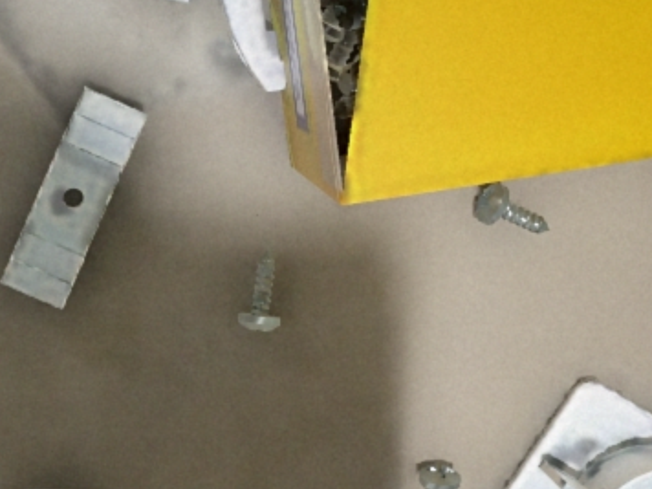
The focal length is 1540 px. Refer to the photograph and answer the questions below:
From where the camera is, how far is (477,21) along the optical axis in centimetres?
18.0

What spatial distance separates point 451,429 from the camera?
0.234 meters

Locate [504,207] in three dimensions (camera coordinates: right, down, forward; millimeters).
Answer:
(25, -5, 224)

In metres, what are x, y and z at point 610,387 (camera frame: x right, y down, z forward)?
(0.042, 0.021, 0.237)

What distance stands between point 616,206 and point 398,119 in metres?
0.063

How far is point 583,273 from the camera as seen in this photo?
0.234m

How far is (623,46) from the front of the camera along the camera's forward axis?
18.3 centimetres

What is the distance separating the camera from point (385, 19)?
178mm

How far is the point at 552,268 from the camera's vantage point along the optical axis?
0.233 metres

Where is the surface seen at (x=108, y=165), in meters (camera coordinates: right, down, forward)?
(-0.030, -0.011, 0.215)

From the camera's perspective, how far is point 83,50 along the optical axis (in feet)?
0.714

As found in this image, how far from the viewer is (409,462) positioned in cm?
23.4

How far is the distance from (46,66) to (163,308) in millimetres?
39

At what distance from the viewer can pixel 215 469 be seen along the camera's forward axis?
230 mm
